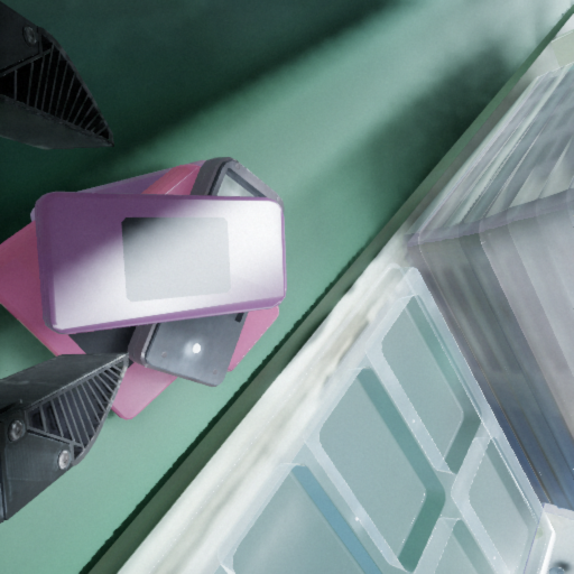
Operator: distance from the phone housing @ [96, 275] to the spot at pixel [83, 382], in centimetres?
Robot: 5.5 centimeters
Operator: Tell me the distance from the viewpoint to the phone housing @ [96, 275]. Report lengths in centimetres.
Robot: 19.8 centimeters
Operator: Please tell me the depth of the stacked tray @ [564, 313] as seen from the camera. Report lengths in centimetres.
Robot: 36.8 centimeters
